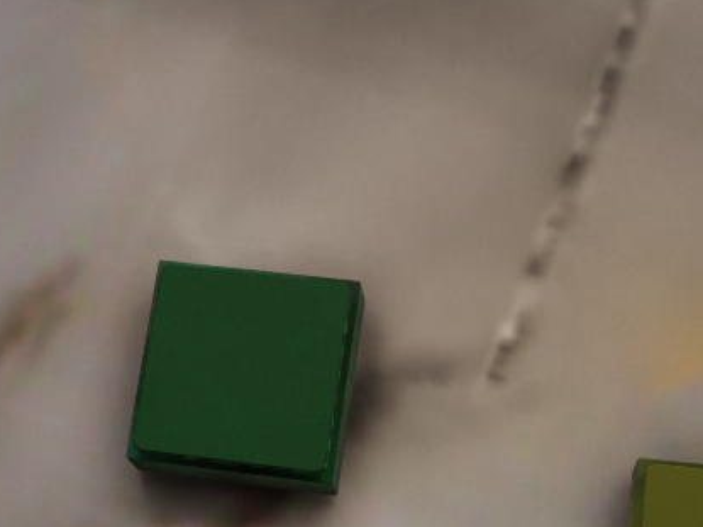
Give me the range from the camera to the olive green toy brick @ column 666, row 504. 25.4 cm
the spot at pixel column 578, row 483 further than 40 cm from cam
(yes/no) no
If I'm looking through this camera, how far away is the spot at pixel column 60, row 343? 28.1 cm
Find the distance between the spot at pixel column 697, row 521 and the camera. 25.3 cm
If I'm looking through this camera, how far away is the spot at pixel column 202, row 148? 28.9 cm
What's the as-the-crow-flies distance from the spot at pixel column 578, row 483 to the spot at pixel column 83, row 70? 10.6 cm
Depth reading at the spot at pixel column 690, row 321? 27.4 cm
